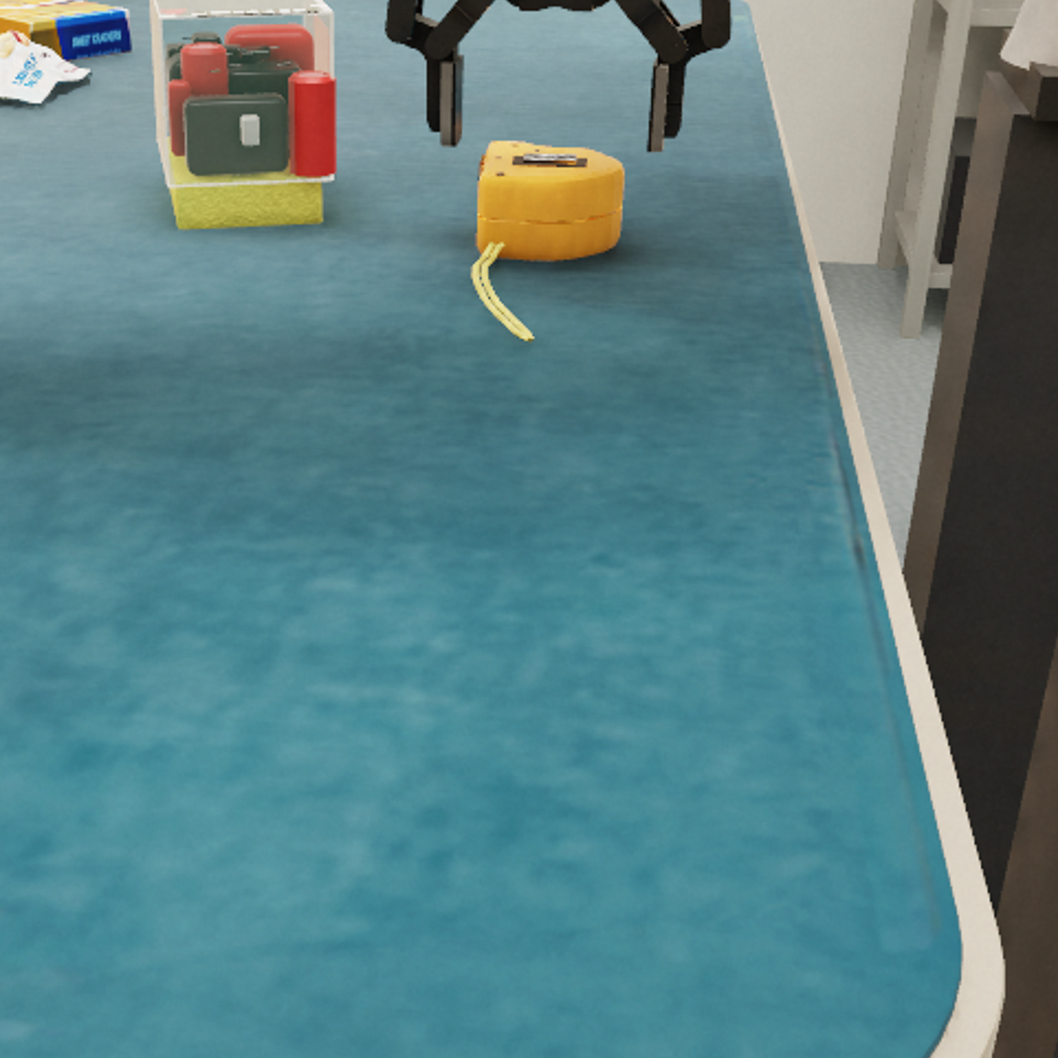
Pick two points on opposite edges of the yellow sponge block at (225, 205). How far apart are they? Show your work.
Actual size ≈ 7.1 cm
Endpoints: (174, 208), (320, 202)
Size in pixels = √((320 - 174)² + (208 - 202)²) = 146 px
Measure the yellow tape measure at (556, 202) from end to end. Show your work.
Actual size ≈ 6.7 cm
Endpoints: (477, 198), (621, 206)
Size in pixels = √((621 - 477)² + (206 - 198)²) = 144 px
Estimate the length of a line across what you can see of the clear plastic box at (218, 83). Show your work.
Actual size ≈ 9.1 cm
Endpoints: (154, 86), (336, 79)
Size in pixels = √((336 - 154)² + (86 - 79)²) = 182 px
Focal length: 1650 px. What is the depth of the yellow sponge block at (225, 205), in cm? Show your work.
Distance from the camera = focal length · actual size / size in pixels = 1650 · 7.1 / 146 = 80.2 cm
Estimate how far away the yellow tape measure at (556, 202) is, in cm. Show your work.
Distance from the camera = focal length · actual size / size in pixels = 1650 · 6.7 / 144 = 76.8 cm
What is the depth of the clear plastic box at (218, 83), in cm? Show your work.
Distance from the camera = focal length · actual size / size in pixels = 1650 · 9.1 / 182 = 82.5 cm
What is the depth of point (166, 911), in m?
0.339
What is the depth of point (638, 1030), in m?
0.307
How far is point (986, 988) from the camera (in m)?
0.321
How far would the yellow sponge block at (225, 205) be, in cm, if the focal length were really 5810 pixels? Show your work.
Distance from the camera = focal length · actual size / size in pixels = 5810 · 7.1 / 146 = 282.5 cm
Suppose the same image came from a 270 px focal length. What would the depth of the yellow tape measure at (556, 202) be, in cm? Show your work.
Distance from the camera = focal length · actual size / size in pixels = 270 · 6.7 / 144 = 12.6 cm
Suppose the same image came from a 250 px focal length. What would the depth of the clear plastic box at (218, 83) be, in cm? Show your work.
Distance from the camera = focal length · actual size / size in pixels = 250 · 9.1 / 182 = 12.5 cm
